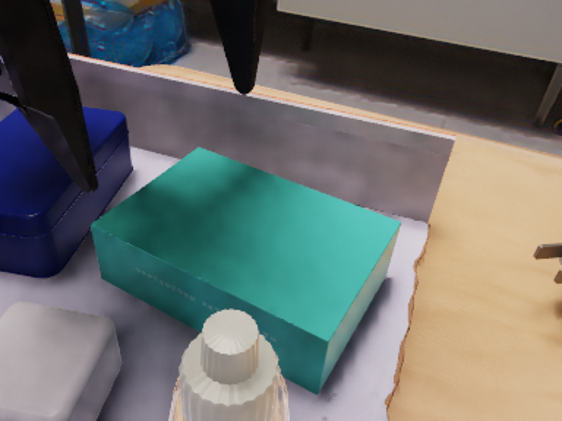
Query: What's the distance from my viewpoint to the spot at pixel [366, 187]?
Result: It's roughly 239mm from the lens.
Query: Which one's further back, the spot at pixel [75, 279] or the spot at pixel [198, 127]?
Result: The spot at pixel [198, 127] is the more distant one.
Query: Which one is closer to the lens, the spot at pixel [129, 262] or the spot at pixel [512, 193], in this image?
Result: The spot at pixel [129, 262], by the look of it.
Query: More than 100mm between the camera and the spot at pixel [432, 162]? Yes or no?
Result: yes
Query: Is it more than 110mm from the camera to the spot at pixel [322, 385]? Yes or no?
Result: yes
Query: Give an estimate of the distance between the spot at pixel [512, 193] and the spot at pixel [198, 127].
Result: I'd say 163mm.
